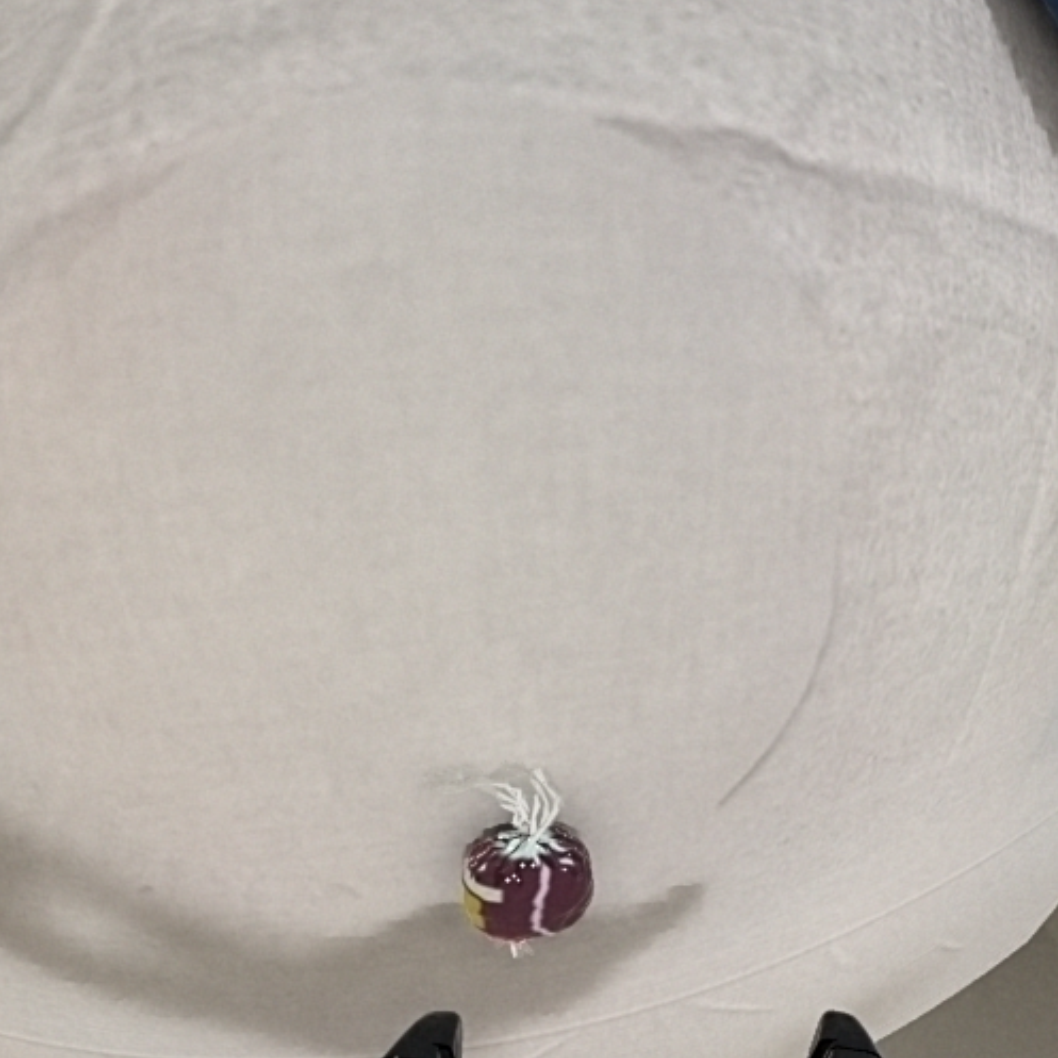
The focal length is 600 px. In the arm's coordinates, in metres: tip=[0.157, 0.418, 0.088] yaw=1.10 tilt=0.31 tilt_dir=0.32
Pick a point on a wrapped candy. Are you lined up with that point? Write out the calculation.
Wrapped candy: at (522, 882)
Where the gripper would land: (512, 900)
Offset right in the picture ≈ 0.002 m
Offset up in the picture ≈ 0.003 m
Picture right, in the arm's axes = (cos(yaw), sin(yaw)) = (cos(1.10), sin(1.10)) = (0.454, 0.891)
Picture up, in the arm's axes = (-sin(yaw), cos(yaw)) = (-0.891, 0.454)
Move = offset right × picture right + offset up × picture up = 0.002 × (0.454, 0.891) + 0.003 × (-0.891, 0.454) = (-0.002, 0.003) m
Target = tip + move = (0.157, 0.418) + (-0.002, 0.003) = (0.155, 0.421) m
Distance to move = √((-0.002)² + 0.003²) = 0.004 m
Lined up (within 0.02 m)? 0.004 < 0.02, so yes
